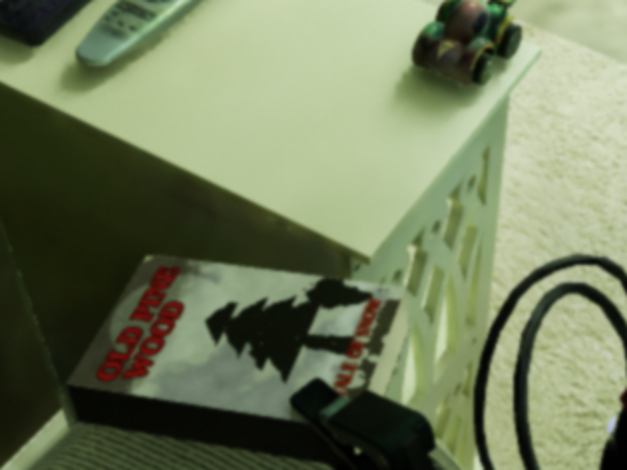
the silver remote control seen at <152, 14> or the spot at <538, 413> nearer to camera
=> the silver remote control seen at <152, 14>
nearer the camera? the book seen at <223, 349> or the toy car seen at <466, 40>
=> the book
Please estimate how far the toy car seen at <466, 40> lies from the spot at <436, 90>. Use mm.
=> 44 millimetres
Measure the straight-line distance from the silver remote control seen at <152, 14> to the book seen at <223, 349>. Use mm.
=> 351 millimetres
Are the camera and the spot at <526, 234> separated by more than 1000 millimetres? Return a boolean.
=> true
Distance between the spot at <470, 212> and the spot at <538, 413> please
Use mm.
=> 654 millimetres
